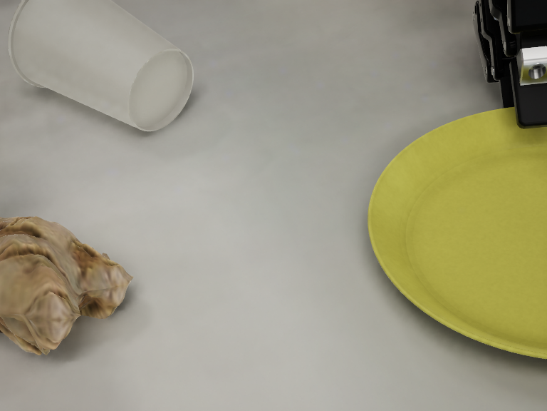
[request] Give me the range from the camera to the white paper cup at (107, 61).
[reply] Measured from the camera, the white paper cup at (107, 61) is 519 mm away.
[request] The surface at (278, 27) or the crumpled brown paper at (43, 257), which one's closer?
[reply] Between the crumpled brown paper at (43, 257) and the surface at (278, 27), the one more in the foreground is the crumpled brown paper at (43, 257).
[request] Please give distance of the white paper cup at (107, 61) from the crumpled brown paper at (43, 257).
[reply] distance from the white paper cup at (107, 61) to the crumpled brown paper at (43, 257) is roughly 171 mm
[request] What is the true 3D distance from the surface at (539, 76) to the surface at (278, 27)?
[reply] distance from the surface at (539, 76) to the surface at (278, 27) is roughly 233 mm
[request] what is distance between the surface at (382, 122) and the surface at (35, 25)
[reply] The Euclidean distance from the surface at (382, 122) to the surface at (35, 25) measures 224 mm.
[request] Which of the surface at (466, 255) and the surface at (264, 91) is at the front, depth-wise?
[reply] Between the surface at (466, 255) and the surface at (264, 91), the one more in the foreground is the surface at (466, 255).
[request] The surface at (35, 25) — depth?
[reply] From the lens, the surface at (35, 25) is about 544 mm away.
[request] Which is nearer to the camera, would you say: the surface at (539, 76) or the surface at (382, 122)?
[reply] Of the surface at (539, 76) and the surface at (382, 122), nearest the camera position is the surface at (539, 76).
